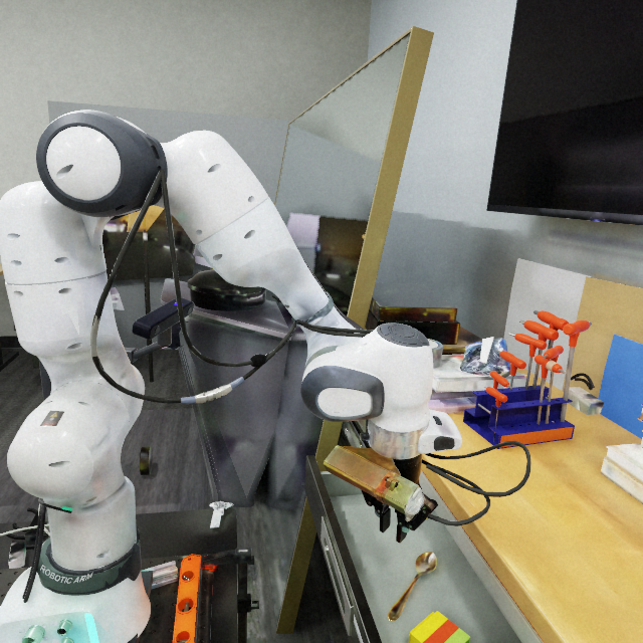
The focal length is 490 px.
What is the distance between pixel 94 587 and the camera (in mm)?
651

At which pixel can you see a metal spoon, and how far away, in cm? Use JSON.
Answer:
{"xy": [425, 566], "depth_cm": 86.9}

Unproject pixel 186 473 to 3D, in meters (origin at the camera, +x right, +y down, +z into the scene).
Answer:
(-0.685, 0.771, 2.472)

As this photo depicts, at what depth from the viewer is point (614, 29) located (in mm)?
1280

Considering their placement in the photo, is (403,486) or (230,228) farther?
(403,486)

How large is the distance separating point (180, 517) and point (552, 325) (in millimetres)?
899

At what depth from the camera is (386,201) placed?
1277 millimetres

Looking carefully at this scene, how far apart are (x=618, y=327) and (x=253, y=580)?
153.8 centimetres

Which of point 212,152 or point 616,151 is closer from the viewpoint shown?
point 212,152

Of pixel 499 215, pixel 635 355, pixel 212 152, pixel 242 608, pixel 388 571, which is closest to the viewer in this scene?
pixel 212 152

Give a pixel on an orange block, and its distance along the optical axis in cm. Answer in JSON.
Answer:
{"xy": [191, 577], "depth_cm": 84.8}

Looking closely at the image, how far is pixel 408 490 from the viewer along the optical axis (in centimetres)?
61.6

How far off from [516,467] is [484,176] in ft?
5.615

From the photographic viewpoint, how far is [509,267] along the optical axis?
2087 millimetres

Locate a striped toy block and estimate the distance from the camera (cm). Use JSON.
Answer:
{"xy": [424, 631], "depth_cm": 70.5}

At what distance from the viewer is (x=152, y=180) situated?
508mm

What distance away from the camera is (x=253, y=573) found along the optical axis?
6.109 ft

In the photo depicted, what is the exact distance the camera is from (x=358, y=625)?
0.672 meters

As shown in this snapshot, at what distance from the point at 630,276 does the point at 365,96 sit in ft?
3.206

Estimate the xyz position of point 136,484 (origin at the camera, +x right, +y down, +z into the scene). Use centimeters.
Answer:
(-89.8, 79.1, 236.2)
